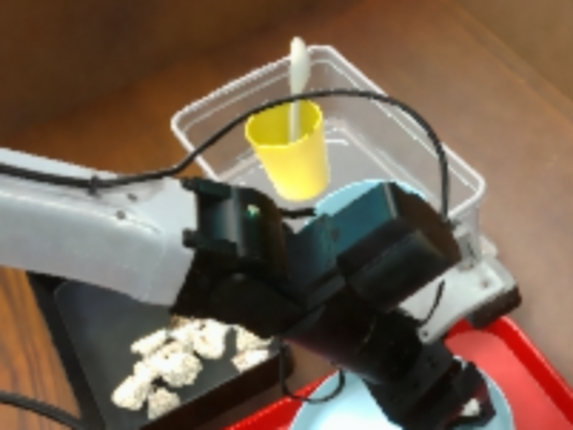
Quick one: depth of the yellow cup at (x=297, y=175)? I need it in mm. Digits only.
Answer:
1026
Work out which of the spot at (x=7, y=81) and the spot at (x=525, y=289) is closer to the camera.
Answer:
spot at (x=525, y=289)
Please compare the spot at (x=534, y=405) and the spot at (x=98, y=252) and say which is nearer to the camera.
Answer:
spot at (x=98, y=252)
